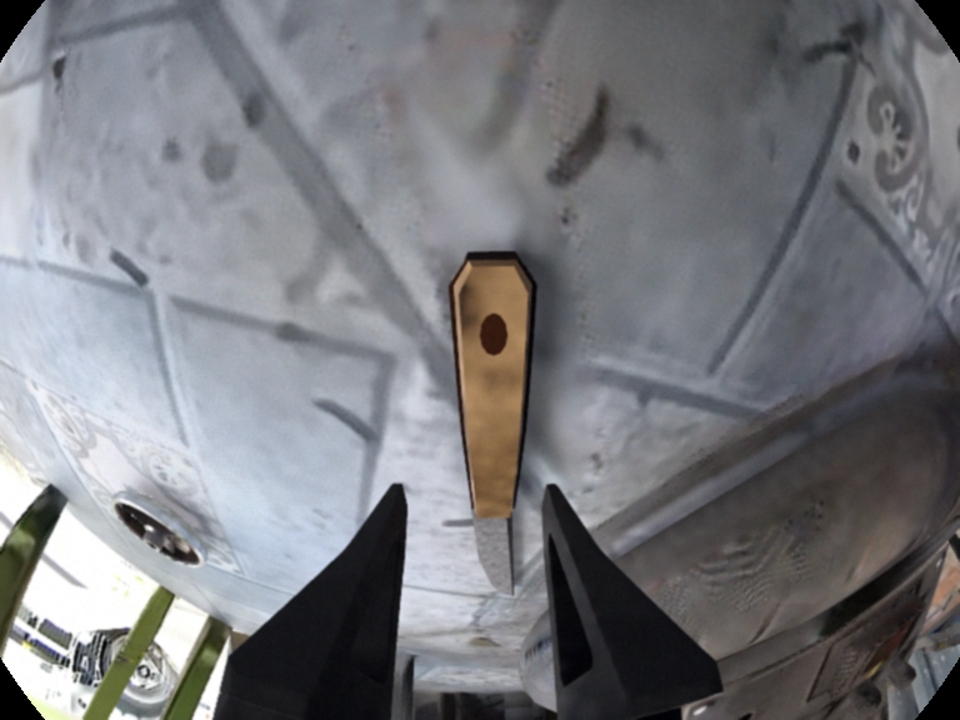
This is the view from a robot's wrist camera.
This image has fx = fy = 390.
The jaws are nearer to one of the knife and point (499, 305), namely the knife.
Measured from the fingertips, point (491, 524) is 1.8 inches away.
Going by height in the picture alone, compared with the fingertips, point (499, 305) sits higher.
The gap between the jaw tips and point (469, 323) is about 2.3 inches.
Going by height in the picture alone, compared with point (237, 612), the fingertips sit higher.
